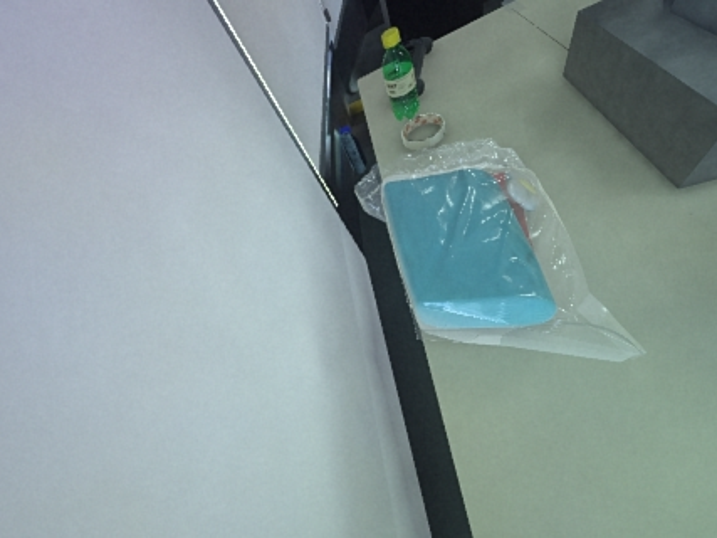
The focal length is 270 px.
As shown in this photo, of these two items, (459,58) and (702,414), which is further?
(459,58)

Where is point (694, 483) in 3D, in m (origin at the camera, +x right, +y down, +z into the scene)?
(0.285, 0.179, 0.239)

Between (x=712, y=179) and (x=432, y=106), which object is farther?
(x=432, y=106)

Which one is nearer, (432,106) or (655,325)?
(655,325)

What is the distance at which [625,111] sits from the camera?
1.300 ft

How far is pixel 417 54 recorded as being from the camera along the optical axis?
2.216 feet

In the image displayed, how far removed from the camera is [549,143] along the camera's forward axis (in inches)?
17.81

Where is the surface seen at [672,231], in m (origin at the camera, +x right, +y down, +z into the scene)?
(0.373, -0.045, 0.333)

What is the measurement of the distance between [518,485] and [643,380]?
0.529ft

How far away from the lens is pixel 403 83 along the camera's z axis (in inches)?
21.35

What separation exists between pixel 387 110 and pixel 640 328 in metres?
0.62

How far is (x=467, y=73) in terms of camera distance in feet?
2.04

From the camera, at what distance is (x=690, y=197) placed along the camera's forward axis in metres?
0.34

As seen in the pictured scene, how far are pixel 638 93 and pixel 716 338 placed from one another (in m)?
0.31

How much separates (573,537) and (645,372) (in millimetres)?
168

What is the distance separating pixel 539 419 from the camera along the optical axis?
0.29m

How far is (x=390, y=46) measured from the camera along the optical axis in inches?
19.75
